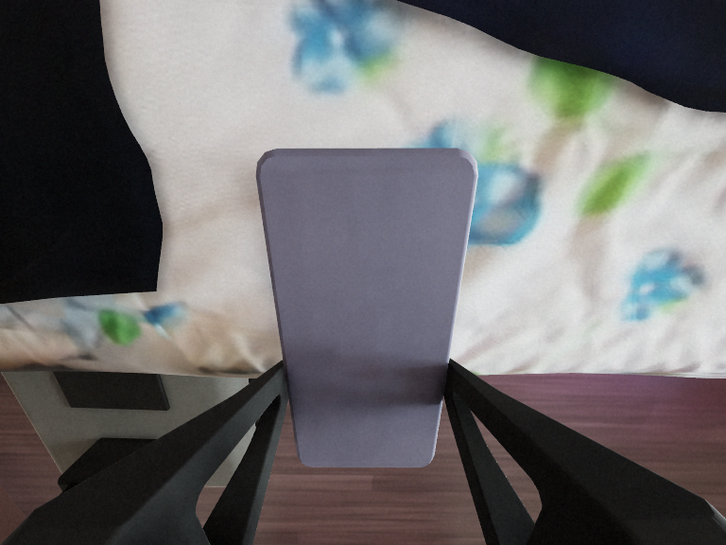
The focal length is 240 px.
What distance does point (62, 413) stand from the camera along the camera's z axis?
50.8 cm

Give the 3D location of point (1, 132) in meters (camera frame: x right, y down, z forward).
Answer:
(-0.186, -0.072, 0.124)

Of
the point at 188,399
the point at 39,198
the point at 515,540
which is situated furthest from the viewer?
the point at 188,399

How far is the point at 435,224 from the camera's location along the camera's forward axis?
8.1 cm

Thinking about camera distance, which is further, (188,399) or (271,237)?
(188,399)

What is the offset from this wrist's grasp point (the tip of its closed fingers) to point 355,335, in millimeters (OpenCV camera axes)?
(-4, -21, -18)

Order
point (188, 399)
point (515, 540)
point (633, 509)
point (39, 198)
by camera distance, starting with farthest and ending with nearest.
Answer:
point (188, 399) → point (39, 198) → point (515, 540) → point (633, 509)

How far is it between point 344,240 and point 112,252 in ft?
0.49

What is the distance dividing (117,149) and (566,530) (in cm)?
21.3

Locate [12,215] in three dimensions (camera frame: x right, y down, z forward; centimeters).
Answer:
(-20.2, -3.3, 13.9)

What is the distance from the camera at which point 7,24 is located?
110 mm

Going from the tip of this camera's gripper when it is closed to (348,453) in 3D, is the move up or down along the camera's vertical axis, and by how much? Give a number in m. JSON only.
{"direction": "down", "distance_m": 0.046}

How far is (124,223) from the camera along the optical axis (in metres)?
0.13

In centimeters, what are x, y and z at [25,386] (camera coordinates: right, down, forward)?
(-67.5, 22.8, 48.2)

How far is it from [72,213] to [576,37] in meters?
0.27

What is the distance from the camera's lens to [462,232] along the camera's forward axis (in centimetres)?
8.2

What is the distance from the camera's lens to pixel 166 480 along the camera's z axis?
47 millimetres

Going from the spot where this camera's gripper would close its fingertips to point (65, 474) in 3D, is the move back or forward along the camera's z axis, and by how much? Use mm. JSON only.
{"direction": "forward", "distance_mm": 349}

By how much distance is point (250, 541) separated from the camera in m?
0.08

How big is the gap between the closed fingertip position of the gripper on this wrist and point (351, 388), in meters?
0.01

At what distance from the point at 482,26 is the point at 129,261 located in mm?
223

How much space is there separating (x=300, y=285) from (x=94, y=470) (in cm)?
73.9

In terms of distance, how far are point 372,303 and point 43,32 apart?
0.635 ft

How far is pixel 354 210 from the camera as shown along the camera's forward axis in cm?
7.9

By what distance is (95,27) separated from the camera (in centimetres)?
11.1

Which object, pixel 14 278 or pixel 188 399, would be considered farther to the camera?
pixel 188 399

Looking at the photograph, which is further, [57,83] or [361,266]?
[57,83]
